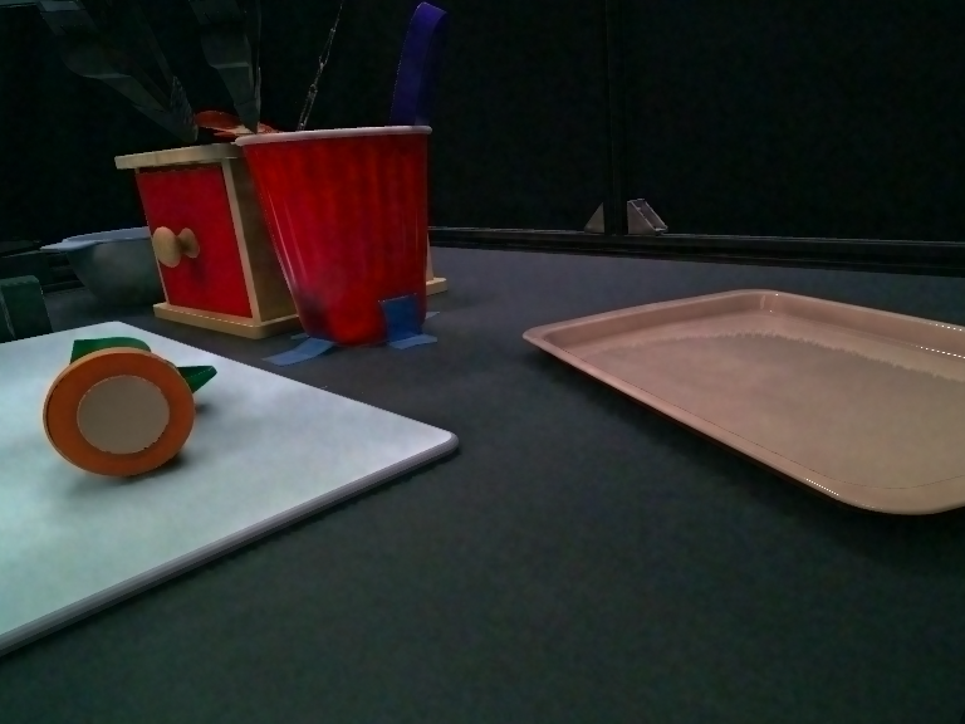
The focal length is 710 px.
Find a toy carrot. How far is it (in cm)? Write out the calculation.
Location: (117, 420)
Edges: (52, 383), (189, 433)
Span in the image = √((189 - 52)² + (433 - 383)²) = 146 px
Actual span ≈ 4.6 cm
Distance = focal length · actual span / span in the image = 710 · 4.6 / 146 = 22.4 cm
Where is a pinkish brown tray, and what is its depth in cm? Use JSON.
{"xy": [809, 390], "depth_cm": 25.7}
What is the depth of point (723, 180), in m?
0.55
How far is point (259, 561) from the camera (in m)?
0.18
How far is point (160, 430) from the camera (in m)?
0.22
